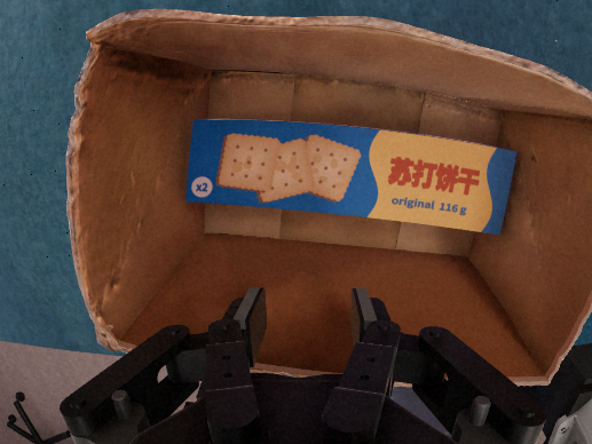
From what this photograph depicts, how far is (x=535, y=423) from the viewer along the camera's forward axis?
0.224 feet

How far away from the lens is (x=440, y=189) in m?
0.23

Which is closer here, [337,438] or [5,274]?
[337,438]

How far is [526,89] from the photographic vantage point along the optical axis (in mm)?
137

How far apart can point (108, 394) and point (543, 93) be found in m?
0.20

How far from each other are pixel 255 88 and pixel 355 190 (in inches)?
4.23

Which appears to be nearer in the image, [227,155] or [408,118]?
[227,155]

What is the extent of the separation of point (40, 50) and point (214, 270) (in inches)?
10.46

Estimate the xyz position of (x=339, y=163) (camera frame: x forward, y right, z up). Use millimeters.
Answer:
(230, 27, 37)

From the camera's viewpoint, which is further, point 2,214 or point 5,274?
point 5,274

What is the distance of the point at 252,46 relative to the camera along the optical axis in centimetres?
15.2

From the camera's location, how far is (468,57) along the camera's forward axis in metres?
0.12

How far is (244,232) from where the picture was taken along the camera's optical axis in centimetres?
30.1

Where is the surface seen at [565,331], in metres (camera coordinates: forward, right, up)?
(0.149, 0.139, -0.053)

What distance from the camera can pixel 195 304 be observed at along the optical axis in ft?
0.67

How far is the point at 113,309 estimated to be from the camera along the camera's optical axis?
6.62 inches

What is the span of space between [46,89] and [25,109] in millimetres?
33
